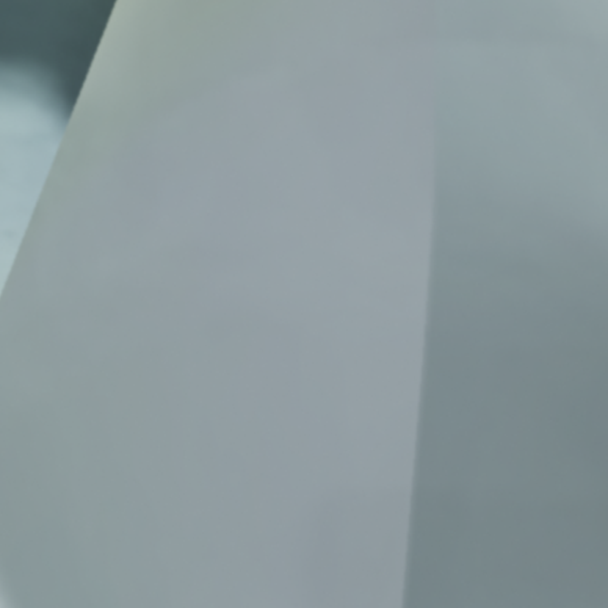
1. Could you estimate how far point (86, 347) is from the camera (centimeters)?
Approximately 6.3 cm.
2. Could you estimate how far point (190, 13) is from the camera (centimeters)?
Approximately 8.4 cm.
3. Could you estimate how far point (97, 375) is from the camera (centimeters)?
Approximately 6.1 cm.
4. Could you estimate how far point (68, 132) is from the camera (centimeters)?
Approximately 9.1 cm.
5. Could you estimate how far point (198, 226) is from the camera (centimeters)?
Approximately 6.2 cm.
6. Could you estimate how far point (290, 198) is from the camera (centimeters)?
Approximately 6.1 cm.
